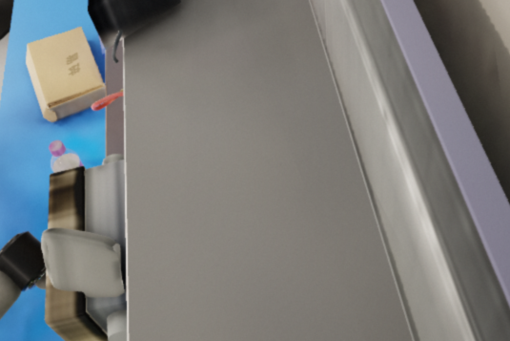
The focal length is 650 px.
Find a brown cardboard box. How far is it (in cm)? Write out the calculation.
Pixel: (56, 58)
Edge pixels: (33, 85), (97, 64)
Size in the image = sqrt((97 - 33)**2 + (85 - 64)**2) = 67 px
True size ~ 18.2 cm
Distance from the camera = focal length * true size / size in the image = 650 * 18.2 / 67 = 176.6 cm
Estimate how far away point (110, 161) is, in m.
0.865
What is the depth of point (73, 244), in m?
0.738
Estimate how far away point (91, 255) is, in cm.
72.9
